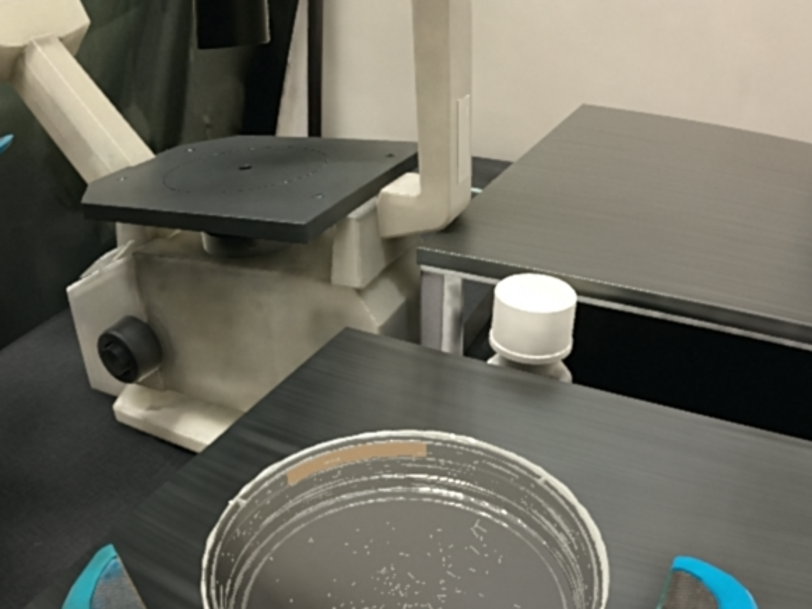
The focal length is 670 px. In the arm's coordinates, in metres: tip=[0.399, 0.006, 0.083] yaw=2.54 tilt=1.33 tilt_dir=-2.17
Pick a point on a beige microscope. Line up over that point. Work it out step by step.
Beige microscope: pixel (217, 296)
Spot straight below the gripper: (408, 599)
Offset right in the image ≈ -0.126 m
Offset up in the image ≈ 0.256 m
Image right, in the arm's axes = (cos(yaw), sin(yaw)) = (cos(2.54), sin(2.54)) = (-0.824, 0.566)
Image up, in the arm's axes = (-sin(yaw), cos(yaw)) = (-0.566, -0.824)
Move = offset right · image right + offset up · image up = -0.126 · (-0.824, 0.566) + 0.256 · (-0.566, -0.824) = (-0.041, -0.282) m
Goal = tip + move = (0.399, 0.006) + (-0.041, -0.282) = (0.358, -0.276) m
Length of the move = √((-0.041)² + (-0.282)²) = 0.285 m
Lined up already (within 0.02 m)? 0.285 ≥ 0.02, so no
